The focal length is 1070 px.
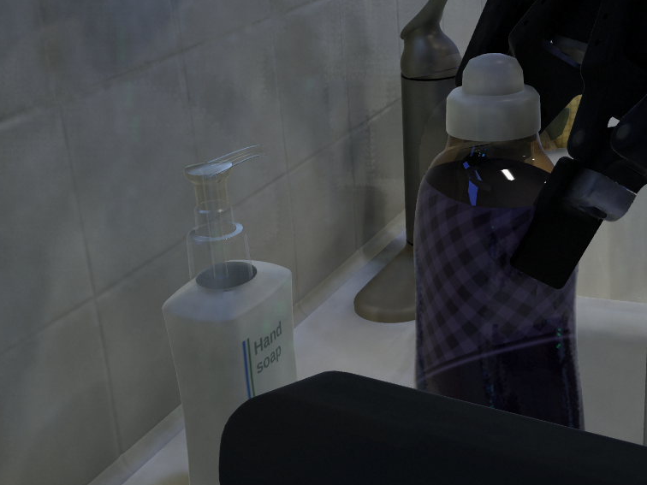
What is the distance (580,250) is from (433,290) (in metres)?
0.05

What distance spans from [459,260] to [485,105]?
0.162 feet

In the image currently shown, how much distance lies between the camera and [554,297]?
34.7 centimetres

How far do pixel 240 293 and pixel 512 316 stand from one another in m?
0.22

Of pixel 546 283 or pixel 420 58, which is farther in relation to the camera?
pixel 420 58

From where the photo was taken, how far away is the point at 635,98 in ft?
1.07

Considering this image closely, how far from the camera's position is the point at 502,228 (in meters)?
0.33

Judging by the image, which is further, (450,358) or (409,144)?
(409,144)

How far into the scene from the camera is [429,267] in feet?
1.18

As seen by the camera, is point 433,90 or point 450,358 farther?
point 433,90

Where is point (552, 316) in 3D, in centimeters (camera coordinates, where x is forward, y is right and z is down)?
(35.0, 7.5, 2.4)

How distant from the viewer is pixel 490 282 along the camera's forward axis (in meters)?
0.34

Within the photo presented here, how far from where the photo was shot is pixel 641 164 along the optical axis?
12.05 inches

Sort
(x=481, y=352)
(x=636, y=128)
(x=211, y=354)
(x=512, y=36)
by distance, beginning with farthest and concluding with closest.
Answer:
1. (x=211, y=354)
2. (x=512, y=36)
3. (x=481, y=352)
4. (x=636, y=128)

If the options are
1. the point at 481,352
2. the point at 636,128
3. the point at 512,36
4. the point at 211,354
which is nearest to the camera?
the point at 636,128

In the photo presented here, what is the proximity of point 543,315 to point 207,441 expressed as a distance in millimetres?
260

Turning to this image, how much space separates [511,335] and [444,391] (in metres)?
0.03

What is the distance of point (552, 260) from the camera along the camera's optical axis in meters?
0.34

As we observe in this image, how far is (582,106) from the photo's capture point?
329 mm

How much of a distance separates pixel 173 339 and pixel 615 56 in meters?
0.29

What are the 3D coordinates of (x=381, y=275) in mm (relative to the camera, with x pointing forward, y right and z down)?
(860, 46, 26)

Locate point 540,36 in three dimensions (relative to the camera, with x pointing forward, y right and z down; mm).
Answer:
(365, 74, -70)

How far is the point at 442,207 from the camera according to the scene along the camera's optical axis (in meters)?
0.35
